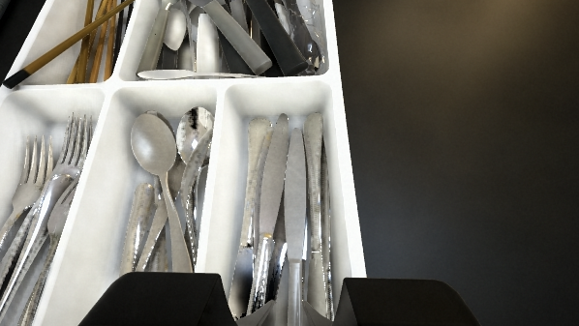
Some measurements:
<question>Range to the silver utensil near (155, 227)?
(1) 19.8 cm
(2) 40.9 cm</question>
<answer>1</answer>
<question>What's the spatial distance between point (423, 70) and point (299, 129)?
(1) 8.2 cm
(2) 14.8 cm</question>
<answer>2</answer>
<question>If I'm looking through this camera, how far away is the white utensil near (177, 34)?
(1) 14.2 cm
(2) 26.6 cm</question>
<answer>2</answer>
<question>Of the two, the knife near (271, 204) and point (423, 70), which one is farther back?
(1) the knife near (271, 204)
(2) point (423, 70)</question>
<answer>2</answer>
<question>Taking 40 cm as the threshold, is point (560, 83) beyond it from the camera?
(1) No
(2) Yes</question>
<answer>1</answer>
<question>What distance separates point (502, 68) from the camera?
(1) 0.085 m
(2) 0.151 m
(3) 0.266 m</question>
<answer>3</answer>
